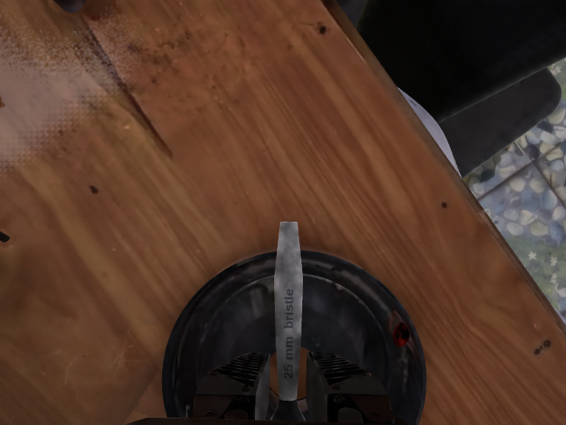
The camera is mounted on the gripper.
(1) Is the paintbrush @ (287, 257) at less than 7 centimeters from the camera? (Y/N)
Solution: N
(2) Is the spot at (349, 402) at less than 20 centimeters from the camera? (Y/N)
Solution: Y
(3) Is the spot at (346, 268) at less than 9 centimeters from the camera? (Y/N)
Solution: N
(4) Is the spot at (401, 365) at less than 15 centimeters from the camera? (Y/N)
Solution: N
